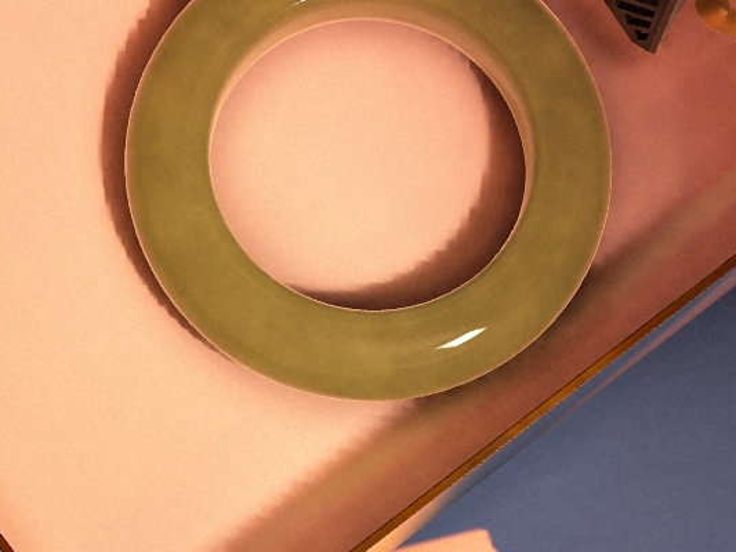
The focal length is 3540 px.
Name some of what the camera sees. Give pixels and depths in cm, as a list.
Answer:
- green jade bangle (178, 148): 59.9 cm

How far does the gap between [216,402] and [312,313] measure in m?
0.03

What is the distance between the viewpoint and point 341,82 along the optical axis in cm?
62.2

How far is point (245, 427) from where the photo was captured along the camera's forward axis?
1.989ft

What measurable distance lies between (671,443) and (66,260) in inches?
4.30

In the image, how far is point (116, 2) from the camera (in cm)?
62.2

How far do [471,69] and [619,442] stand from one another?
0.07 metres

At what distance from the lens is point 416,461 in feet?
1.99

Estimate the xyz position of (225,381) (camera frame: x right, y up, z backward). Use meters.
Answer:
(-0.024, -0.018, -0.608)

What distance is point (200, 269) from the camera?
59.5cm

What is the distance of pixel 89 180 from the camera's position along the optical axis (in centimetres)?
61.5

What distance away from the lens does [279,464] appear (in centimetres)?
60.5

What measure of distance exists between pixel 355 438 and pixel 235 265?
0.124 ft

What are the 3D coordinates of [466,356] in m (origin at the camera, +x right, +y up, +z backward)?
(0.017, -0.014, -0.596)

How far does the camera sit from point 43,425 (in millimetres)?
604
